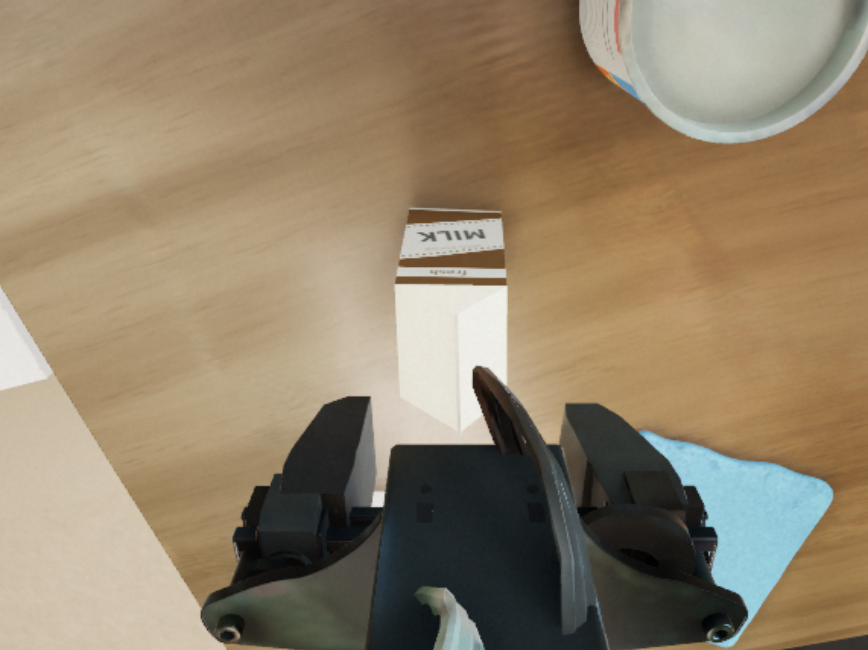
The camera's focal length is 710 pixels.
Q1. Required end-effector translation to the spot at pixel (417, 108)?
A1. left 17 millimeters, up 60 millimeters and forward 125 millimeters

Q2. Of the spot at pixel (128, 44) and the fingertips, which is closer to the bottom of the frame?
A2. the fingertips

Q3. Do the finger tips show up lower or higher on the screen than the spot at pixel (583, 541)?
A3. higher

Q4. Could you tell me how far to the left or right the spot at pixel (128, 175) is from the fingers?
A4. left 133 millimeters

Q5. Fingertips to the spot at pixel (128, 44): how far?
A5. roughly 194 millimeters

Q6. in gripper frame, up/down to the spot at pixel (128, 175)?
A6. up 35 millimeters

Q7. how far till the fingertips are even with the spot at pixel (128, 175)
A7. roughly 125 millimeters

